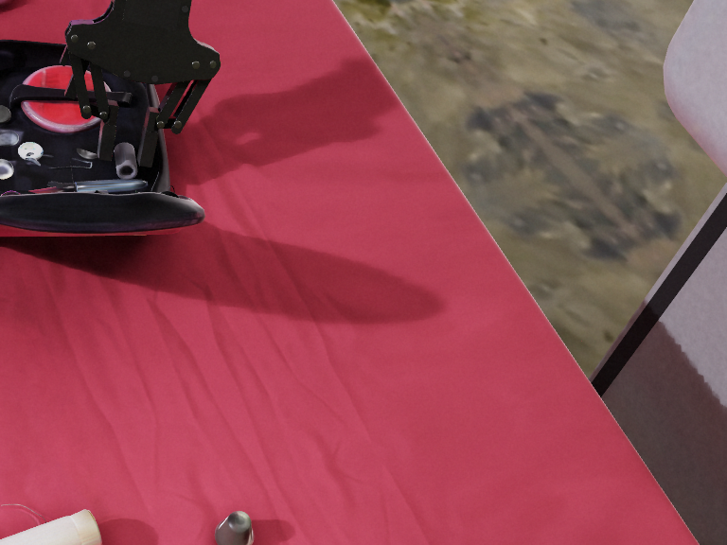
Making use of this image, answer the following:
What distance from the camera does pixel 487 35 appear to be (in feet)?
7.355

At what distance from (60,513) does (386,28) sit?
1.736 m

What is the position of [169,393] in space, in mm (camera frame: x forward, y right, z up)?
(617, -104, -65)

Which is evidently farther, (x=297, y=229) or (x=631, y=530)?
(x=297, y=229)

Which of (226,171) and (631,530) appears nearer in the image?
(631,530)

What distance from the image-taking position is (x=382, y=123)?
791 millimetres

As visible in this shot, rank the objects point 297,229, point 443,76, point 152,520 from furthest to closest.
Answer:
point 443,76 → point 297,229 → point 152,520

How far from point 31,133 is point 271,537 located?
11.57 inches

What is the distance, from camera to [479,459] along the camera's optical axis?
0.639 meters

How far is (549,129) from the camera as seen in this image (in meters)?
2.091

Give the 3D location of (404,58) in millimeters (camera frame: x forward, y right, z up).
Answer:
(2137, 76, 398)

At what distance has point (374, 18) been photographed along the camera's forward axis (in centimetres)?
219.8

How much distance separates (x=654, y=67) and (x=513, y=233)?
0.626m

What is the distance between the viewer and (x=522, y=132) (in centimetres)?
206.7

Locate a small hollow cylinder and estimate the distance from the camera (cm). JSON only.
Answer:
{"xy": [121, 162], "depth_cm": 68.4}

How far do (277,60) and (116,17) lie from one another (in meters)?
0.174

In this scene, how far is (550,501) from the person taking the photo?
63.3 centimetres

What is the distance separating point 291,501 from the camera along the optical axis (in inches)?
23.41
